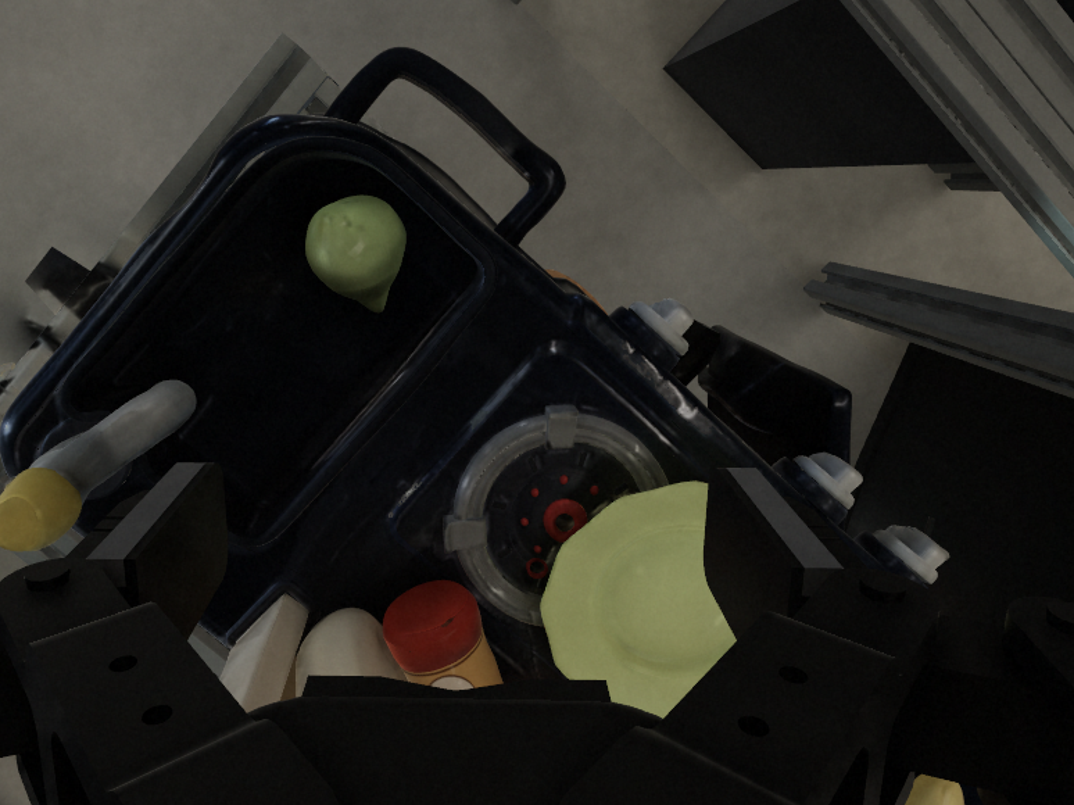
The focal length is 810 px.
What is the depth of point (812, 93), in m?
0.57
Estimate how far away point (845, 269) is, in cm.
77.2
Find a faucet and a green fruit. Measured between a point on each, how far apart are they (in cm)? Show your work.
Faucet: pixel (61, 476), depth ≈ 25.3 cm
Green fruit: pixel (343, 236), depth ≈ 26.9 cm
Gap across the image ≈ 11.5 cm
Depth gap = 26.9 − 25.3 = 1.6 cm
Distance = √(gap across the image² + depth gap²) = √(11.5² + 1.6²) = 11.6 cm
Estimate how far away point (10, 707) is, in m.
0.10
